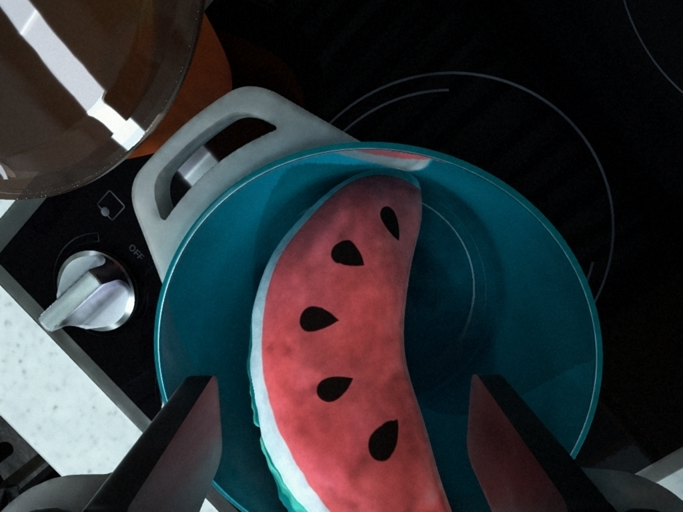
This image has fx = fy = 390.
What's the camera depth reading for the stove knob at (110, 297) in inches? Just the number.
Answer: 7.4
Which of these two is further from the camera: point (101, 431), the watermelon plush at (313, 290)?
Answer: point (101, 431)
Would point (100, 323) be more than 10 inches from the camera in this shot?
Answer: Nope.
